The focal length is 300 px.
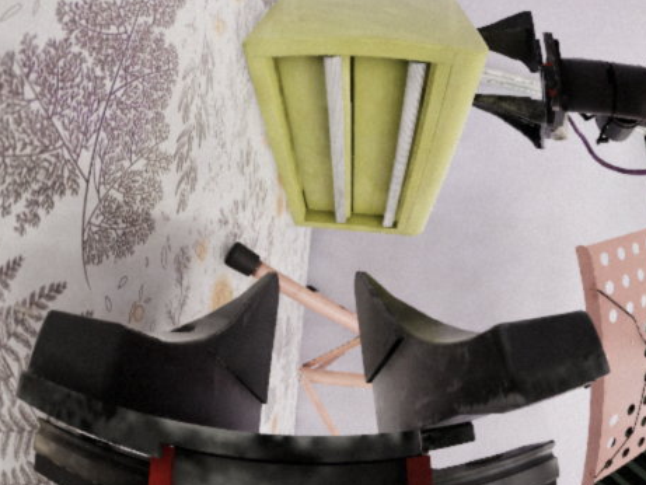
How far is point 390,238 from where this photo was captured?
56.0 cm

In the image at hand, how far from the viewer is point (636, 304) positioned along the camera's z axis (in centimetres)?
27.2

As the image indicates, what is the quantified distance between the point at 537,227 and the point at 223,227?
2.000ft

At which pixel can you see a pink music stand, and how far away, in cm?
(608, 400), 25.4 cm

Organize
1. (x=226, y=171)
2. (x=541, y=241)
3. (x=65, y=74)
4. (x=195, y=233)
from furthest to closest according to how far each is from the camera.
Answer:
(x=541, y=241) > (x=226, y=171) > (x=195, y=233) > (x=65, y=74)

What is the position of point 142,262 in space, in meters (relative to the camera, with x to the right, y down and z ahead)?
(-0.084, 0.010, 0.122)

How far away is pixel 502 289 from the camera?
526 millimetres

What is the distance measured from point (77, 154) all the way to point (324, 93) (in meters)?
0.211

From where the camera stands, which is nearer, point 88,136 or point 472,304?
point 88,136

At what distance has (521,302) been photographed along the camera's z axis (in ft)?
1.702

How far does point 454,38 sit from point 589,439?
0.529m

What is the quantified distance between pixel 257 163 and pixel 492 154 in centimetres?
51.1

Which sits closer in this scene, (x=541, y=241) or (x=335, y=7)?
(x=335, y=7)

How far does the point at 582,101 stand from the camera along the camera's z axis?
0.185 metres

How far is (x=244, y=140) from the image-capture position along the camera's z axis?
0.738ft

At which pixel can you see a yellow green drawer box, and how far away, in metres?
(394, 73), 0.211 metres

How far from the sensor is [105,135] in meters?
0.089

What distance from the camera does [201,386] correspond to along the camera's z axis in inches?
2.32

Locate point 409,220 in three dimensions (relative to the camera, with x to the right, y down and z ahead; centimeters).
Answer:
(11.2, -2.8, 37.4)
